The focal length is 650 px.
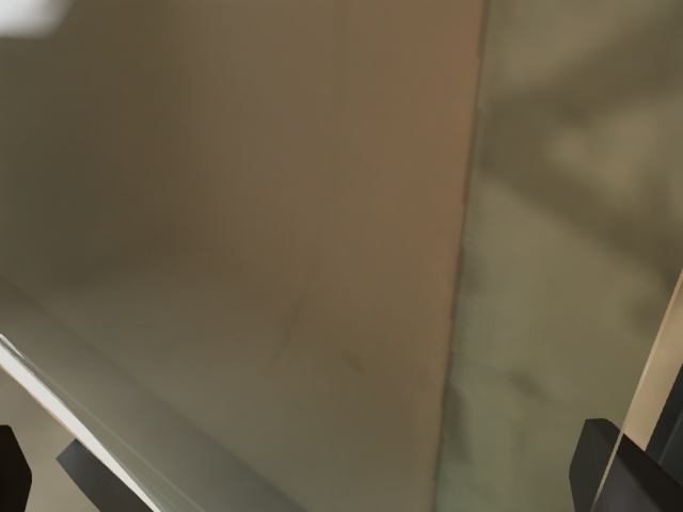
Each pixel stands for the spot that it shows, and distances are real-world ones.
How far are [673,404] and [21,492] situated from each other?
0.395 feet

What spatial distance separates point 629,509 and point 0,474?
8.8cm

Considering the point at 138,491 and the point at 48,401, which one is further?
the point at 48,401

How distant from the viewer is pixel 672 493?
0.078m

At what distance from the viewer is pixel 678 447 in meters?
0.117

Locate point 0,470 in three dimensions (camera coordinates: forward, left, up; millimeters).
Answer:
(97, 51, -32)

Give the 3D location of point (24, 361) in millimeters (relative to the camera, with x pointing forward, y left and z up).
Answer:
(470, 229, -76)

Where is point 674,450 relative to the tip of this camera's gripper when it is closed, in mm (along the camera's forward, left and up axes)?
(16, -67, -5)

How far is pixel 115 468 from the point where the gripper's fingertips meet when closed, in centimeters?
35.8

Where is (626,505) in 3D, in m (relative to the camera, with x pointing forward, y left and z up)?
(0.083, -0.036, -0.032)

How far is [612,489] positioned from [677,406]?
5.2 cm

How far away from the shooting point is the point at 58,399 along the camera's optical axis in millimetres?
431

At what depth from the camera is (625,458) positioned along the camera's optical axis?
85 millimetres

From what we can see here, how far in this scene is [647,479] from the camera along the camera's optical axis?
81mm

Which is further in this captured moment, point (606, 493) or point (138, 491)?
point (138, 491)

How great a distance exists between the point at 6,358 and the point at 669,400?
0.460m

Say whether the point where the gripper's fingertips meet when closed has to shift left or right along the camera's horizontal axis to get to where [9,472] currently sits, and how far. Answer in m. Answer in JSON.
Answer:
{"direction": "left", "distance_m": 0.044}

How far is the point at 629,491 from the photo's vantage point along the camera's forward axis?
82 millimetres

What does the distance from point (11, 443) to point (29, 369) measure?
40.3 centimetres

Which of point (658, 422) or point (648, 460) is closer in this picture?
point (648, 460)

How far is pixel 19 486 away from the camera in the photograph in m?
0.103

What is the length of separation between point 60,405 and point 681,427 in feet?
1.339

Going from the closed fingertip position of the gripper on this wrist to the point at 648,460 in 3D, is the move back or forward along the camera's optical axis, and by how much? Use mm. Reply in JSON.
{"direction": "back", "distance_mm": 17}

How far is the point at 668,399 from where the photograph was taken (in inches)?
5.13

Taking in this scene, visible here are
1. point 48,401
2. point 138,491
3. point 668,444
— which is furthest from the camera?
point 48,401

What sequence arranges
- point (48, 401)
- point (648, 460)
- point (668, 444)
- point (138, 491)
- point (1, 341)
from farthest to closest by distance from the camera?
point (1, 341), point (48, 401), point (138, 491), point (668, 444), point (648, 460)

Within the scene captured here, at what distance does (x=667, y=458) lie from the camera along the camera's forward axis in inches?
4.71
